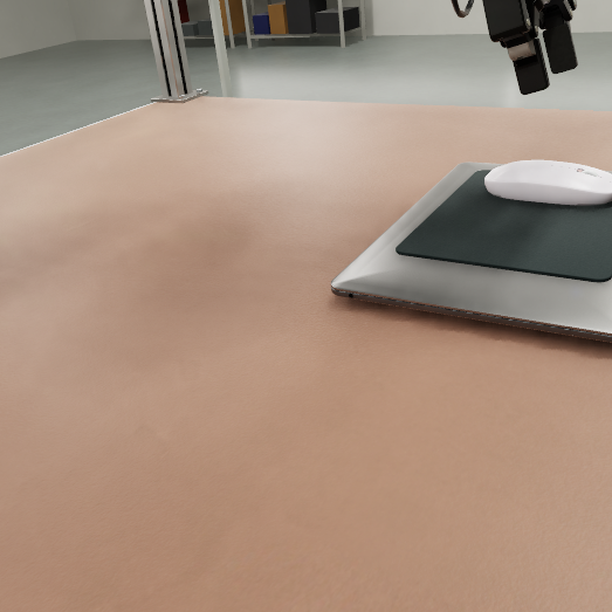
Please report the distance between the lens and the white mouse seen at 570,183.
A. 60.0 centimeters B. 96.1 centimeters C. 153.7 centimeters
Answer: A
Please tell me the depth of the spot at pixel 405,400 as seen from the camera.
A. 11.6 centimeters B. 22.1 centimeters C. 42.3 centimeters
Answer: C
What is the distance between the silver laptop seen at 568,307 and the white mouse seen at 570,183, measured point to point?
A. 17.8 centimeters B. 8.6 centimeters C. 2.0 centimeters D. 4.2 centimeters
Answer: A
